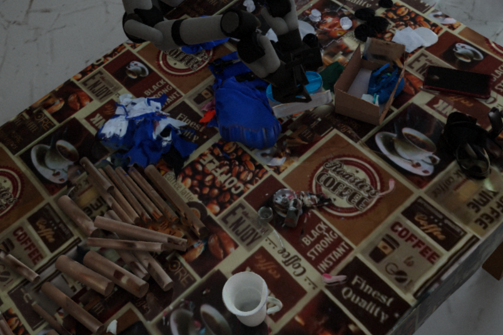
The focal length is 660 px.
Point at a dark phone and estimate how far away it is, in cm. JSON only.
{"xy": [480, 87], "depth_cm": 164.5}
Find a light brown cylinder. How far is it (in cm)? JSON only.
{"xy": [106, 223], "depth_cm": 153.0}
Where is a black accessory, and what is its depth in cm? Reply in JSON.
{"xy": [463, 140], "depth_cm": 153.4}
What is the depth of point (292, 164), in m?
1.614
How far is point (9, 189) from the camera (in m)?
1.708
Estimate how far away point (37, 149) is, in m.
1.774
